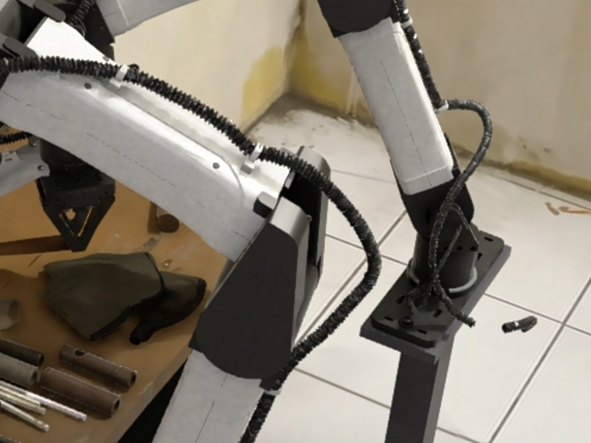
Could you estimate how far the spot at pixel (24, 172) is from the camera? [feet] -> 5.4
How far away from the viewer does the dark cloth located at (95, 278) sit? [feet] -> 5.7
Could you tell me how far apart the spot at pixel (24, 172) and the dark cloth located at (95, 278) really are? [feet] -> 0.5
How far is the spot at pixel (43, 229) from the spot at pixel (477, 267)? [feet] -> 1.5
Guess how far the spot at pixel (477, 267) is from the lens. [feet] -> 6.0
Please report the distance between the lens and the spot at pixel (36, 392). [feet] -> 5.4
